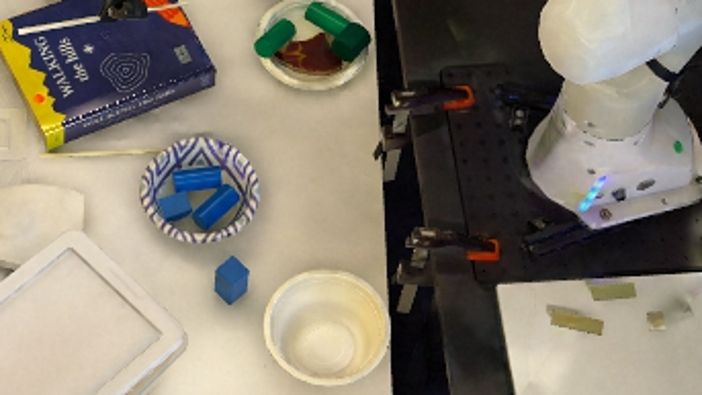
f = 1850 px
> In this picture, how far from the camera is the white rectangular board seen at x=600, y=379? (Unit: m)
2.15
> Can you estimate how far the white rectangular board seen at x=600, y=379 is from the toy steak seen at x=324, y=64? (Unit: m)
0.62
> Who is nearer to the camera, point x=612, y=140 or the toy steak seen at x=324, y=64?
point x=612, y=140
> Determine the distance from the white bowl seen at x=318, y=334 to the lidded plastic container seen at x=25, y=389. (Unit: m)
0.38
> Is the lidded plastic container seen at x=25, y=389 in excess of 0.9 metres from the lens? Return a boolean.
True
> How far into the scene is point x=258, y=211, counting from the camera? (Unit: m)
2.39
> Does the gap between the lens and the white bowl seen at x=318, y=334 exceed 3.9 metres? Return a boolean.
False
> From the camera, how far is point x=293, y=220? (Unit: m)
2.39
